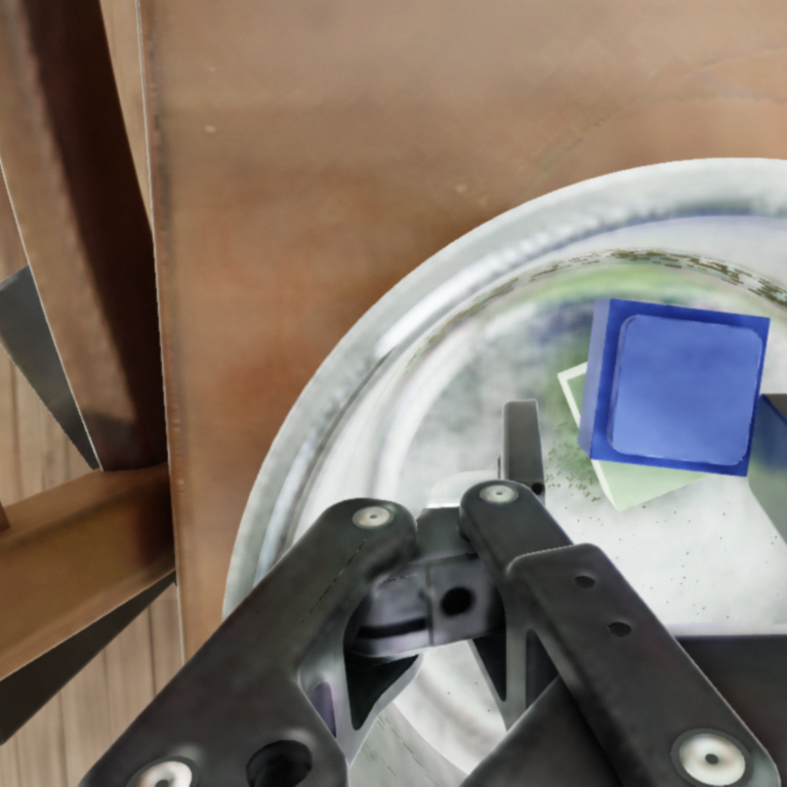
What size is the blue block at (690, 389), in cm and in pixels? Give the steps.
True size ≈ 3.5 cm
Edges: (585, 376), (758, 398)
Apparent size = √((758 - 585)² + (398 - 376)²) = 174 px
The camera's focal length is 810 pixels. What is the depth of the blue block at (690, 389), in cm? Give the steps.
Depth = focal length × true size / apparent size = 810 × 3.5 / 174 = 16.3 cm
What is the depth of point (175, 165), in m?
0.191
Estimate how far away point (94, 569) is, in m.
0.192
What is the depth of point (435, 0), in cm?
18.9
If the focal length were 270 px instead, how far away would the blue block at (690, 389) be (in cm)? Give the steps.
Depth = focal length × true size / apparent size = 270 × 3.5 / 174 = 5.4 cm
